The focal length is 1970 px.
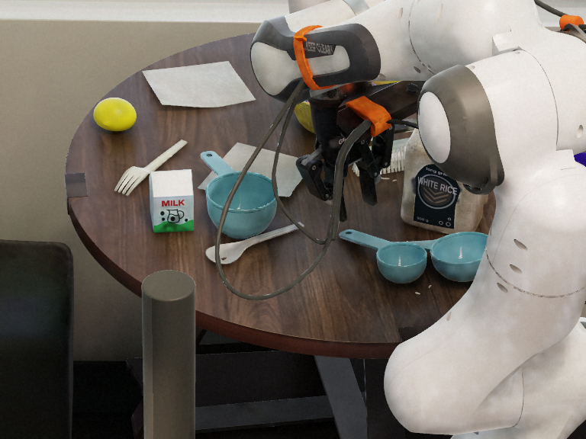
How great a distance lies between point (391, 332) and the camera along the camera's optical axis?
2332 mm

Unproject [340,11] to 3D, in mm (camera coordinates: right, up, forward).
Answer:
(53, 231, 2186)

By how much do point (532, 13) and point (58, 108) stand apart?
5.537ft

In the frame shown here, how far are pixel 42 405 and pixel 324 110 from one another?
1.059 metres

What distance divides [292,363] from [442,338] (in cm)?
97.7

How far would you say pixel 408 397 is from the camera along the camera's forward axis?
2.003 m

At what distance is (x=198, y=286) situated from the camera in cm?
239.7

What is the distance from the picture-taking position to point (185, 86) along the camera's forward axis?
2785 millimetres

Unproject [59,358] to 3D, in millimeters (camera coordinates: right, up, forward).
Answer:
(-373, -222, 3142)

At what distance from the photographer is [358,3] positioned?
7.204 ft

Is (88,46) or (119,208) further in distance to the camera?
(88,46)

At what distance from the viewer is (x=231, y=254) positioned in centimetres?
245.2

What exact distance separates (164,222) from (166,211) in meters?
0.017

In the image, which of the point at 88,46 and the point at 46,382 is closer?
the point at 46,382

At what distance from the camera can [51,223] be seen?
11.811ft

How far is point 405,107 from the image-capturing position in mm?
2290
